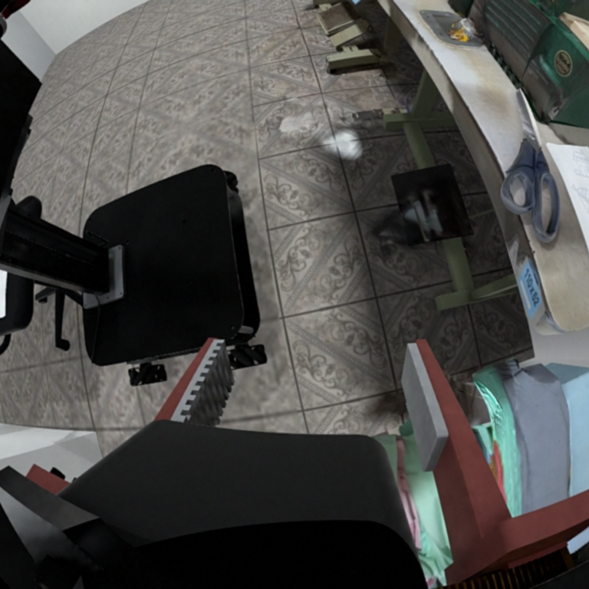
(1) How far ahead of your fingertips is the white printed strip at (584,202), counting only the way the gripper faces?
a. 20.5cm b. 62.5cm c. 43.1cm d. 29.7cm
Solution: a
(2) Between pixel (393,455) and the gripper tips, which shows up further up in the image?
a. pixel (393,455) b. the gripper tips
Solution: b
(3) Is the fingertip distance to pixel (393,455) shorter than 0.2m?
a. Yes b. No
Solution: b
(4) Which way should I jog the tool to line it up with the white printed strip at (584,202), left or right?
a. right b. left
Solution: a
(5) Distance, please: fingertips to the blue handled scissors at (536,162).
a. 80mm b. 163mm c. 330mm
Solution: c
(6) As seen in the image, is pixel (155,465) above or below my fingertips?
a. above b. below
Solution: b
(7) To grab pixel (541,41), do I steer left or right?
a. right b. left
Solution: a
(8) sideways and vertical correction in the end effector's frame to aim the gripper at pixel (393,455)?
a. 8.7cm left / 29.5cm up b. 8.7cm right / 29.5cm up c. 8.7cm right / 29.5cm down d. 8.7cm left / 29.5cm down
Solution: c
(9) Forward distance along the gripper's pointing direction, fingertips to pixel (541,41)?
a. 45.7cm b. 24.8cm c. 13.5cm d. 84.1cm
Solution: b
